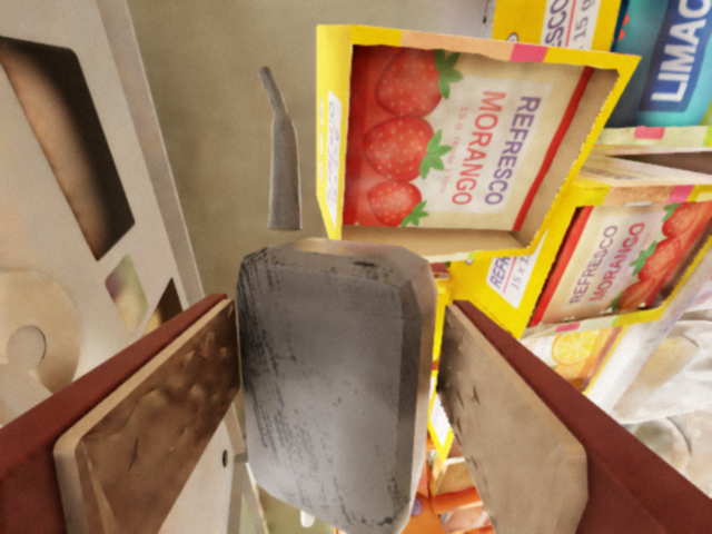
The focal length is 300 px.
Input: Is the point at 176,82 less than 0.1 m from the camera?
Output: No.
Input: Does the point at 659,223 lie beyond 0.32 m of the camera?
Output: No.
Input: Which object lies further away from the lens, the point at 585,464 or the point at 258,228?
Output: The point at 258,228.
Input: Which is more close to camera, the point at 501,100 or the point at 245,109?
Output: The point at 501,100.
Input: Where along the depth axis is the point at 308,66, counting from the camera (m)? A rough figure will do.
Output: 0.34 m.
Input: Tell me how far it is between the point at 501,100 and the point at 245,109. (Unit: m) A rough figure will do.
Output: 0.31 m.
Input: distance the point at 258,228 and the point at 176,82
(Unit: m) A rough figure will do.
Output: 0.19 m.
